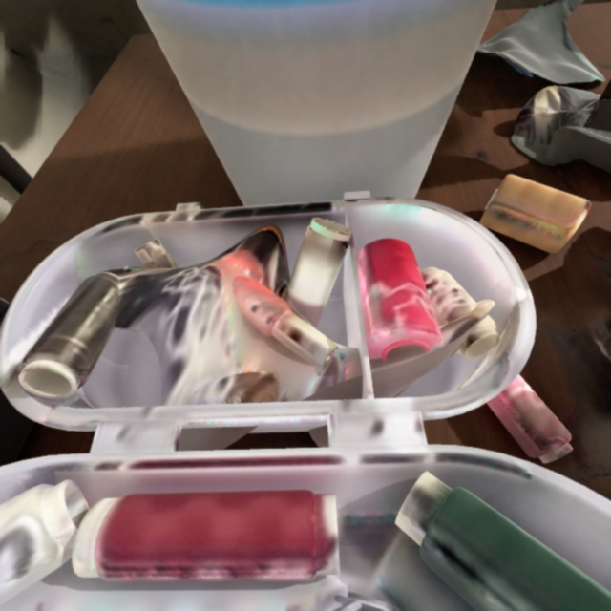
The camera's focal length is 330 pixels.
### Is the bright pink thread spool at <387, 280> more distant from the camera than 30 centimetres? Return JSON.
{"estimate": false}

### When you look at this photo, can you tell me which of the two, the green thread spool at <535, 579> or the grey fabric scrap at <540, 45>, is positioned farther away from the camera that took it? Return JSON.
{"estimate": "grey fabric scrap"}

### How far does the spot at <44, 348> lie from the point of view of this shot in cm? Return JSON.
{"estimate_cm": 10.6}

